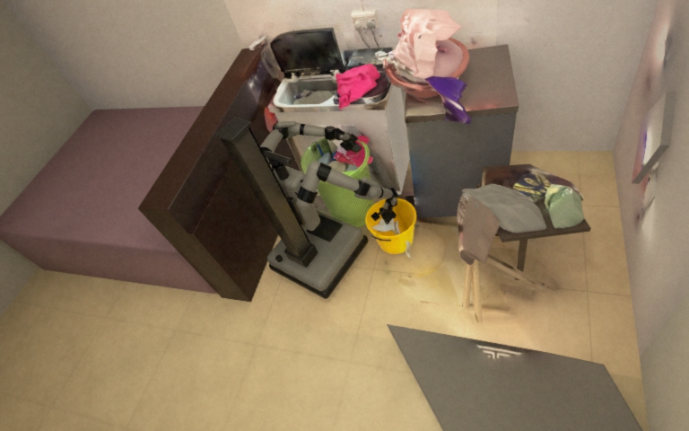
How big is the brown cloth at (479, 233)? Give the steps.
Real size: about 28.9 cm
Opposite edges: (479, 201), (479, 261)
Size in the image = 261 - 201 = 60 px
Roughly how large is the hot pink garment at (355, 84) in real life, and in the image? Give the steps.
Real size: about 25.1 cm
Opposite edges: (337, 91), (377, 78)
Size in the image = sqrt((377 - 337)^2 + (91 - 78)^2) = 42 px
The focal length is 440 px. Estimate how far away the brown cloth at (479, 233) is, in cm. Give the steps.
Distance from the camera = focal length * real size / size in the image = 440 * 28.9 / 60 = 211.9 cm
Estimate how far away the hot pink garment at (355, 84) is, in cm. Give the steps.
Distance from the camera = focal length * real size / size in the image = 440 * 25.1 / 42 = 263.0 cm
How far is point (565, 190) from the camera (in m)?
2.098
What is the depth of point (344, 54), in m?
2.764
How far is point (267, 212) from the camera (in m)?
2.347
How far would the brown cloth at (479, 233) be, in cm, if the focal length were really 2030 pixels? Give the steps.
Distance from the camera = focal length * real size / size in the image = 2030 * 28.9 / 60 = 977.8 cm
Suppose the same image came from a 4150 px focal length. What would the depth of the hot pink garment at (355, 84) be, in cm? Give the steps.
Distance from the camera = focal length * real size / size in the image = 4150 * 25.1 / 42 = 2480.1 cm
